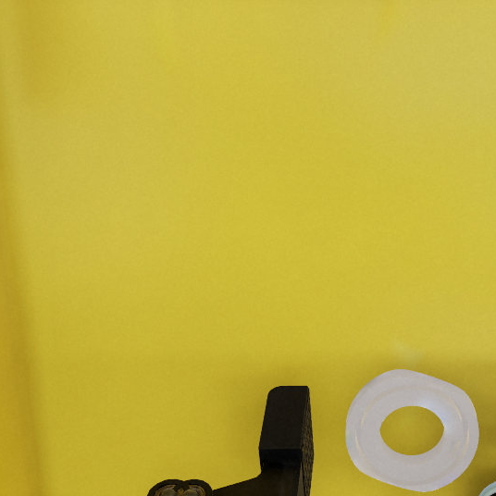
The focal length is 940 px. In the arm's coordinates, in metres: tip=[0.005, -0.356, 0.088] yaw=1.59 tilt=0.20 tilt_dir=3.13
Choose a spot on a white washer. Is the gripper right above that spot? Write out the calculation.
White washer: pixel (358, 434)
Spot straight below the gripper: (417, 408)
Offset right in the image ≈ -0.012 m
Offset up in the image ≈ -0.006 m
Image right, in the arm's axes = (cos(yaw), sin(yaw)) = (cos(1.59), sin(1.59)) = (-0.019, 1.000)
Image up, in the arm's axes = (-sin(yaw), cos(yaw)) = (-1.000, -0.019)
Move = offset right × image right + offset up × image up = -0.012 × (-0.019, 1.000) + (-0.006) × (-1.000, -0.019) = (0.006, -0.012) m
Goal = tip + move = (0.005, -0.356) + (0.006, -0.012) = (0.011, -0.368) m
Distance to move = √(0.006² + (-0.012)²) = 0.013 m
Lined up (within 0.02 m)? 0.013 < 0.02, so yes
